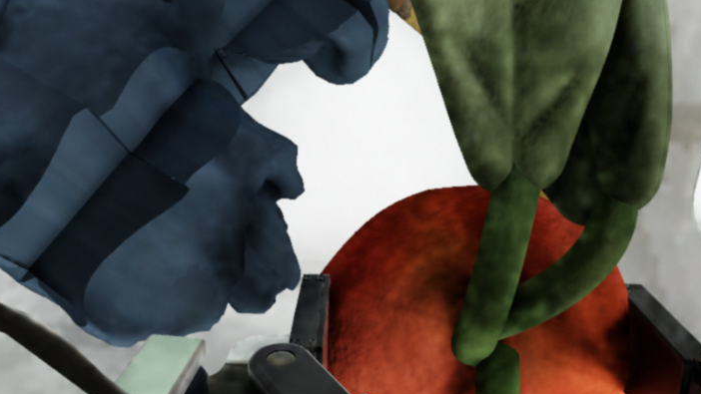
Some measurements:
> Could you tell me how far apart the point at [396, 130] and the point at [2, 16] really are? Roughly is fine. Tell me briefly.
approx 20 centimetres
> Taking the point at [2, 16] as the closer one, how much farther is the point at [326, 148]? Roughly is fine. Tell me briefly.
Depth difference is 13 centimetres.
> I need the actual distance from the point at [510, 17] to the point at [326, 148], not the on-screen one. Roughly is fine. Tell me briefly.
About 25 centimetres apart.
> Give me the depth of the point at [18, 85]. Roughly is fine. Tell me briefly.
It's about 22 centimetres away.
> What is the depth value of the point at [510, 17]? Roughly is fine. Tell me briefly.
Estimated at 12 centimetres.
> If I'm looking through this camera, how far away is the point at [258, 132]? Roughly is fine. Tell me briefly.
Estimated at 24 centimetres.
